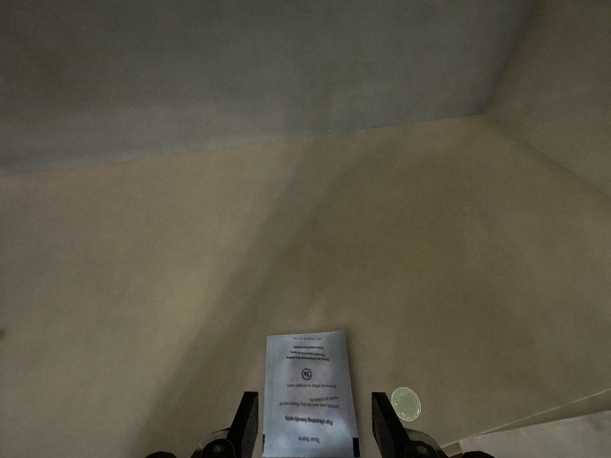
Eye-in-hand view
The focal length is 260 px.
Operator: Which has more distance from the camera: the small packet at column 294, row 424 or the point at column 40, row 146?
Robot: Of the point at column 40, row 146 and the small packet at column 294, row 424, the camera is farther from the point at column 40, row 146.
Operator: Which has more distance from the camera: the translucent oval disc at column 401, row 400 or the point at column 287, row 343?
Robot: Of the point at column 287, row 343 and the translucent oval disc at column 401, row 400, the camera is farther from the point at column 287, row 343.
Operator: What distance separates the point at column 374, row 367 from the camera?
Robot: The distance from the camera to the point at column 374, row 367 is 20.2 cm.
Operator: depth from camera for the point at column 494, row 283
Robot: The point at column 494, row 283 has a depth from the camera of 24.9 cm.
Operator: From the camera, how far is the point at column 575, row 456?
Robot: The point at column 575, row 456 lies at roughly 35.6 cm from the camera.
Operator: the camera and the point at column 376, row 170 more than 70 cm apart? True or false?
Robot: false
